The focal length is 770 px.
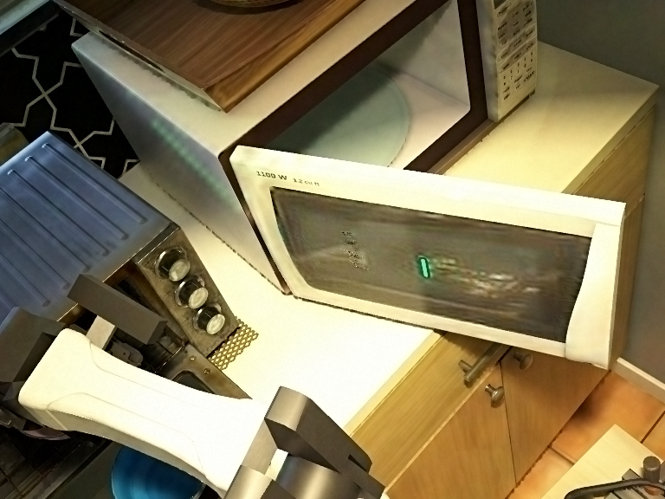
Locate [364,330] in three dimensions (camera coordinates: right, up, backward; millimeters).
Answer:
(44, -110, -1052)

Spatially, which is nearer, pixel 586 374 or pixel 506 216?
pixel 506 216

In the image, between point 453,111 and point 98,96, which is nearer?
point 453,111

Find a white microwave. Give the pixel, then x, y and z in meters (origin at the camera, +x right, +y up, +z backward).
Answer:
(317,203), at (-0.017, 0.052, -0.862)

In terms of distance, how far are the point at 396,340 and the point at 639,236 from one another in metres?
0.693

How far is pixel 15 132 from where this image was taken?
1149mm

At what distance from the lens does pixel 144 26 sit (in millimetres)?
1062

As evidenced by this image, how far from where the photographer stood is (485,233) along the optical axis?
2.591ft

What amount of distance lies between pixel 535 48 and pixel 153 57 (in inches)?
22.56

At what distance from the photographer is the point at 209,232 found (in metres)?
1.232

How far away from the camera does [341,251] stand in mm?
919

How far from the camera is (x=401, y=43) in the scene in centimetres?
119.9

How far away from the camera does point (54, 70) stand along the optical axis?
1183 mm

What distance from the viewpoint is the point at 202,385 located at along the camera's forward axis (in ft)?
3.224

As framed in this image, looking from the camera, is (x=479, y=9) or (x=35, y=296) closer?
(x=35, y=296)

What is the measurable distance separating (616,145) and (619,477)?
0.495 meters

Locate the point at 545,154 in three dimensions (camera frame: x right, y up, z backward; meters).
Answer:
(0.321, 0.143, -1.167)

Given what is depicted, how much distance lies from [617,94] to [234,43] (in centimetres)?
61.3
